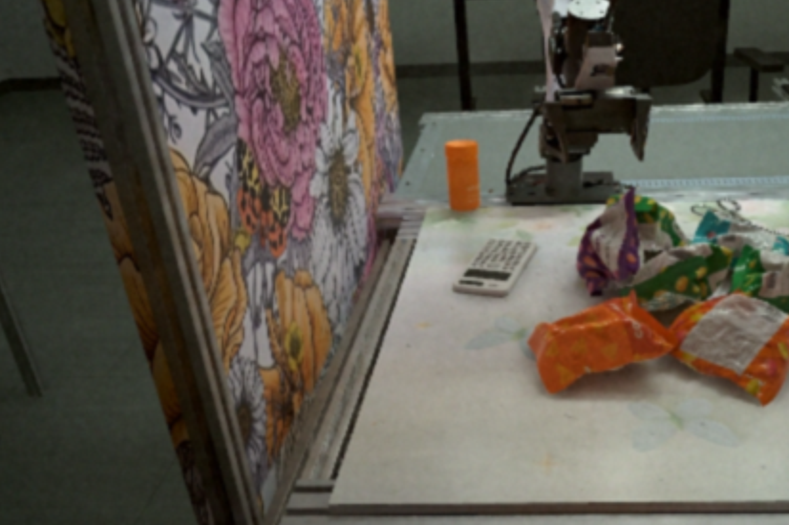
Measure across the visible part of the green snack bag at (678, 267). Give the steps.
True span: about 6.5 cm
Edges: (675, 248), (685, 301)
Apparent span = sqrt((685 - 675)^2 + (301 - 248)^2) = 54 px
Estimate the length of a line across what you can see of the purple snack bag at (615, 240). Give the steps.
True span: about 8.3 cm
Edges: (579, 247), (639, 237)
Apparent span = sqrt((639 - 579)^2 + (247 - 237)^2) = 61 px
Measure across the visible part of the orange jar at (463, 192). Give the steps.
True span: about 8.7 cm
Edges: (463, 158), (463, 211)
Apparent span = 211 - 158 = 53 px
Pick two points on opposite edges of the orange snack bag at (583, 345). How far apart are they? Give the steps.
True span: about 14.6 cm
Edges: (537, 362), (656, 319)
Apparent span = sqrt((656 - 537)^2 + (362 - 319)^2) = 127 px
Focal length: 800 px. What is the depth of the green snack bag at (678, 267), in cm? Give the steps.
Depth = focal length * true span / apparent span = 800 * 6.5 / 54 = 96.3 cm
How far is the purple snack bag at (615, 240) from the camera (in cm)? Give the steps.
Depth = focal length * true span / apparent span = 800 * 8.3 / 61 = 108.9 cm
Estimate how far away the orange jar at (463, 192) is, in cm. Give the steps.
Depth = focal length * true span / apparent span = 800 * 8.7 / 53 = 131.3 cm
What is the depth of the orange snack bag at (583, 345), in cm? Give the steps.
Depth = focal length * true span / apparent span = 800 * 14.6 / 127 = 92.0 cm
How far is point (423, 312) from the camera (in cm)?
103.9
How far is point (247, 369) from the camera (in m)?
0.77
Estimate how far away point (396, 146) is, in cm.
156.4
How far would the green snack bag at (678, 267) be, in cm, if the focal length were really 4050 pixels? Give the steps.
Depth = focal length * true span / apparent span = 4050 * 6.5 / 54 = 487.5 cm
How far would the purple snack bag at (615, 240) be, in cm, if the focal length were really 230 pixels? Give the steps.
Depth = focal length * true span / apparent span = 230 * 8.3 / 61 = 31.3 cm
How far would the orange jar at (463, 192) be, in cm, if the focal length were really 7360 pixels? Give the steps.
Depth = focal length * true span / apparent span = 7360 * 8.7 / 53 = 1208.2 cm
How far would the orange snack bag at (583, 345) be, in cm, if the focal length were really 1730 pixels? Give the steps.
Depth = focal length * true span / apparent span = 1730 * 14.6 / 127 = 198.9 cm
